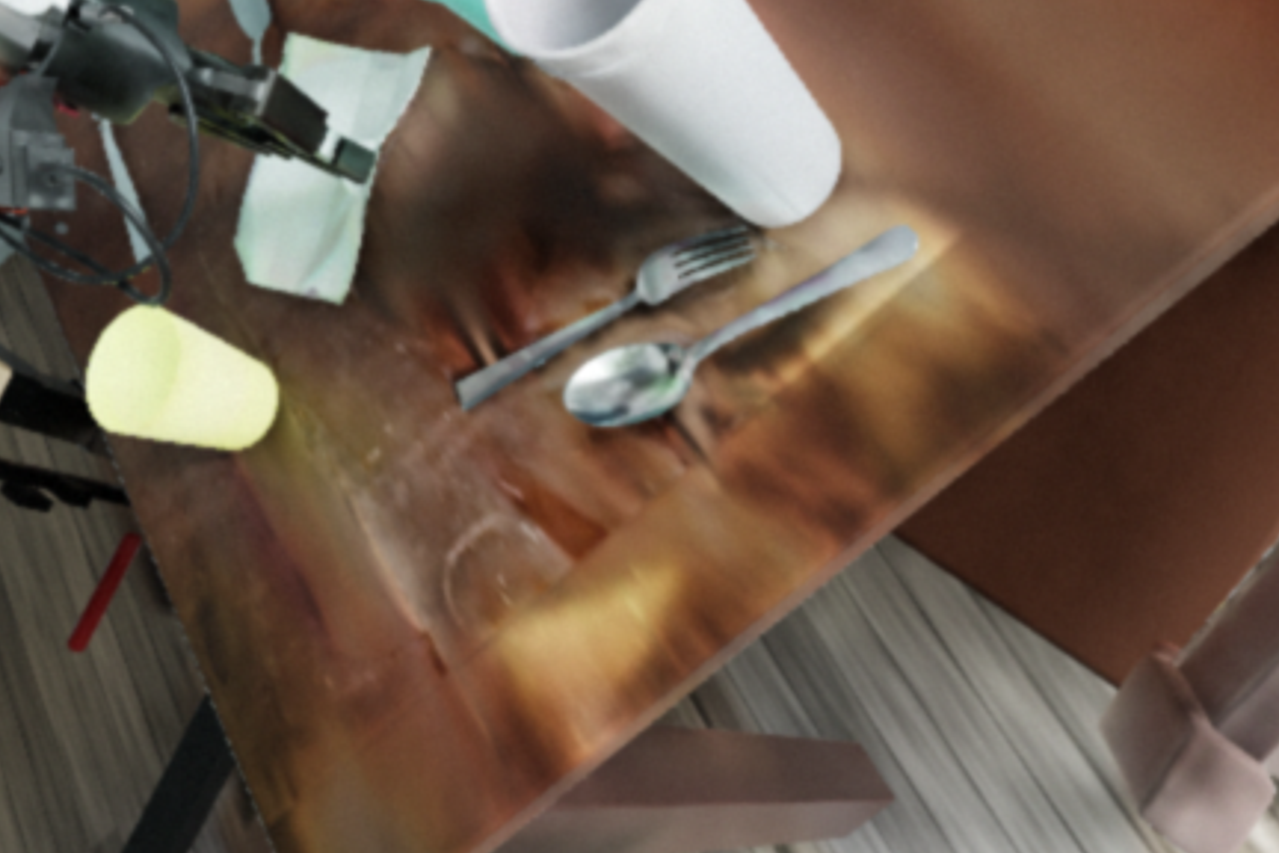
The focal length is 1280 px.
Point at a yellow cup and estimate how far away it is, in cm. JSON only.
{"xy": [176, 392], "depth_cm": 72.1}
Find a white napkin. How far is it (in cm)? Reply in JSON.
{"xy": [300, 208], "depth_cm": 82.4}
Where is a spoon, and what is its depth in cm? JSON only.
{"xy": [640, 377], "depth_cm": 68.7}
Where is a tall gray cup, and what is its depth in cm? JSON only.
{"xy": [643, 13], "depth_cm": 48.8}
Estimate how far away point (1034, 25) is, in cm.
64.0
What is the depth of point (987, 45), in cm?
64.9
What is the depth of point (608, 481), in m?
0.691
